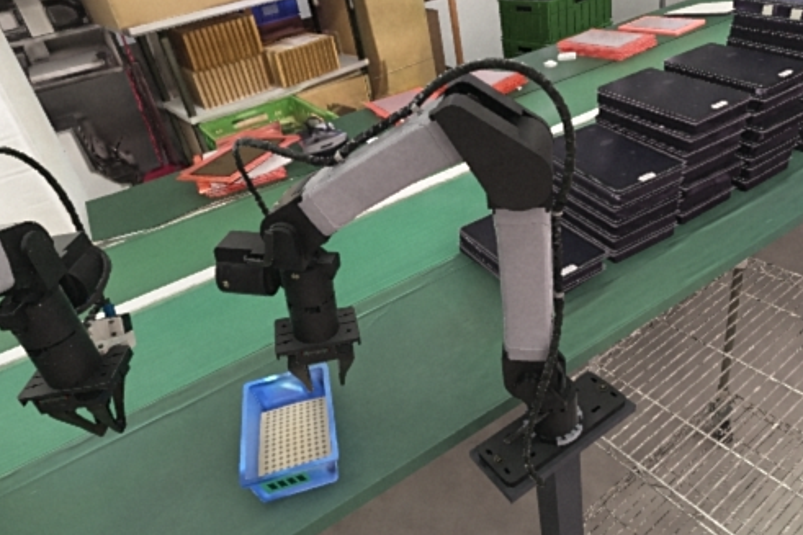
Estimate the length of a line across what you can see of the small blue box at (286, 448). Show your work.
Real size ≈ 17.0 cm
Endpoints: (277, 374), (292, 493)
Size in the image = √((292 − 277)² + (493 − 374)²) = 120 px
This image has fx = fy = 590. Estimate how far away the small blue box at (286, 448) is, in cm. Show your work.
Distance = focal length × real size ÷ size in the image = 590 × 17.0 ÷ 120 = 83.6 cm
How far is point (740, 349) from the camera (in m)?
1.83
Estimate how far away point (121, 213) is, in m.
1.56
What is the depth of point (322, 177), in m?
0.59
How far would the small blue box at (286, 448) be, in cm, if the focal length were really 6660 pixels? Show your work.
Distance = focal length × real size ÷ size in the image = 6660 × 17.0 ÷ 120 = 943.5 cm
